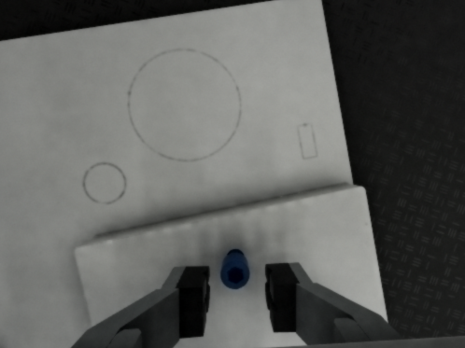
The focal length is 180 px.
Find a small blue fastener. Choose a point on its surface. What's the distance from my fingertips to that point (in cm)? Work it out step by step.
Where the fingertips would meet: at (237, 279), depth ≈ 8.3 cm
Small blue fastener: at (237, 265), depth ≈ 7.9 cm
Ahead = object depth − fingertip depth = 7.9 − 8.3 = -0.4 cm
Right of the fingertips ≈ 0.0 cm
Down from the fingertips ≈ -0.8 cm
Distance = √(ahead² + right² + down²) = √((-0.4)² + 0.0² + (-0.8)²) = 0.9 cm
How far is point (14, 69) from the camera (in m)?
0.096
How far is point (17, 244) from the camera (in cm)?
9.9
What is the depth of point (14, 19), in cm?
10.2
